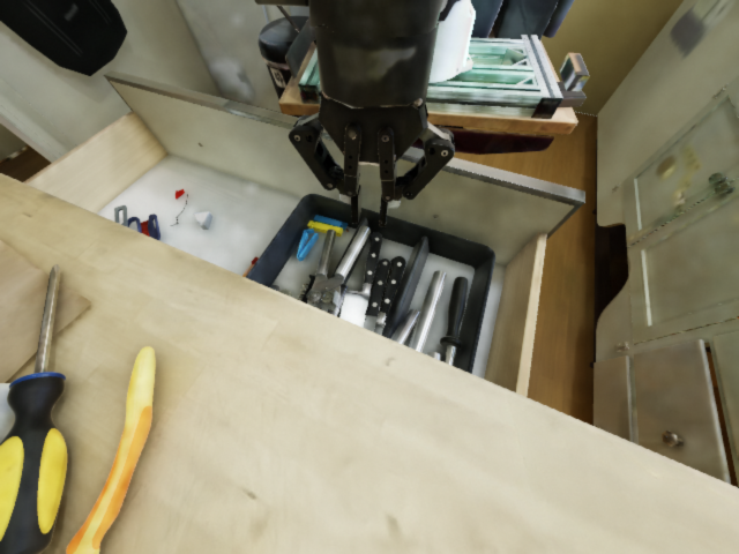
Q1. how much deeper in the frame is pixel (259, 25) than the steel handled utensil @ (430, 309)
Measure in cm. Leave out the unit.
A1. 106.7

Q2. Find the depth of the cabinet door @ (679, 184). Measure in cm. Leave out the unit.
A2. 81.8

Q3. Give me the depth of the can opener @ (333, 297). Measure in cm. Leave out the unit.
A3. 34.7

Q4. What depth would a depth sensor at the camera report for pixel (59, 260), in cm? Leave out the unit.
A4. 22.0

